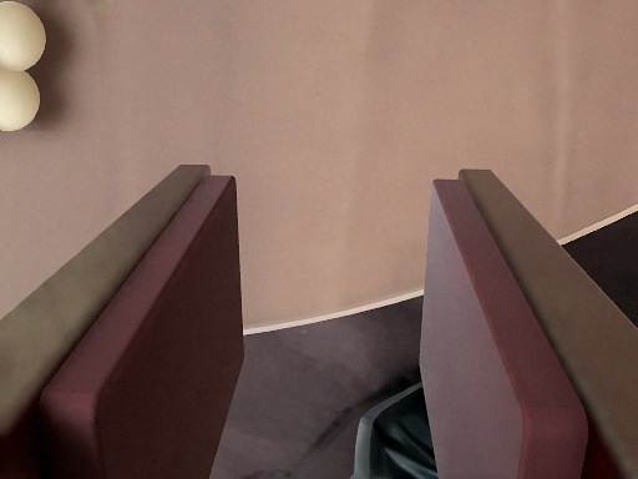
1. Pixel (x=234, y=250) vs pixel (x=30, y=91): is the first one nearer the camera?
1) Yes
2) No
1)
2. Depth to pixel (x=229, y=201), please.
1) 67 mm
2) 38 mm
1)
3. When you look at this photo, can you tell me which of the two, pixel (x=509, y=347) or pixel (x=472, y=202), is positioned farther away from the camera that took it?
1) pixel (x=509, y=347)
2) pixel (x=472, y=202)
2)
